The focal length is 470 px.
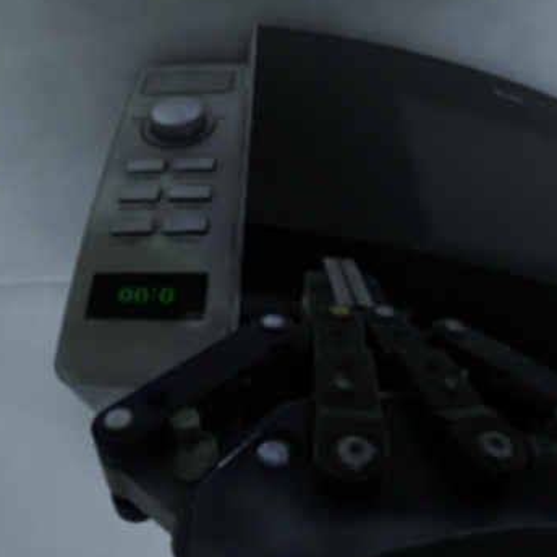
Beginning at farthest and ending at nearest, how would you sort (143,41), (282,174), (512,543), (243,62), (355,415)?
(243,62) > (143,41) > (282,174) > (355,415) > (512,543)

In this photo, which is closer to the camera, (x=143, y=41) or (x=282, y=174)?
(x=282, y=174)

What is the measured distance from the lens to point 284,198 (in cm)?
20.2

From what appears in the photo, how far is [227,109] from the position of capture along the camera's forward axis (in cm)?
28.4

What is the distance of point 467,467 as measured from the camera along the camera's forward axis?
2.73 inches

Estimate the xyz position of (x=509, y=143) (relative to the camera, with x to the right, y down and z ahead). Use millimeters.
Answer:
(139, -88, 259)

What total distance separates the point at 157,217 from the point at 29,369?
388 mm

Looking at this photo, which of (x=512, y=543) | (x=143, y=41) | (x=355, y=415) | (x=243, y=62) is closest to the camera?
(x=512, y=543)

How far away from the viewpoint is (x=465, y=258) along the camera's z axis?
0.200 m

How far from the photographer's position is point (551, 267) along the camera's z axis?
209mm

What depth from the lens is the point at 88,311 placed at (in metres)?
0.202

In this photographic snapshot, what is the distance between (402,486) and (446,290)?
0.427ft

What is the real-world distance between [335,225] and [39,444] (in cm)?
44.2

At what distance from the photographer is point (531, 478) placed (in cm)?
7.3

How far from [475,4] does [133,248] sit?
0.920 ft

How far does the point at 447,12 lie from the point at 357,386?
308 millimetres

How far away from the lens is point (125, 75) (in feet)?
1.093

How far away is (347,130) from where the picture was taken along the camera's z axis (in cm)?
23.5

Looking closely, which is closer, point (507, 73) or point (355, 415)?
point (355, 415)

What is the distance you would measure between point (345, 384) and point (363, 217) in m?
0.125

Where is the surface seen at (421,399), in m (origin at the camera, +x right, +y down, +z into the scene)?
(0.028, 0.023, 0.088)

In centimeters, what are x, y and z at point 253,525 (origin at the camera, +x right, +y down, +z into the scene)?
(-0.4, 3.7, 6.4)
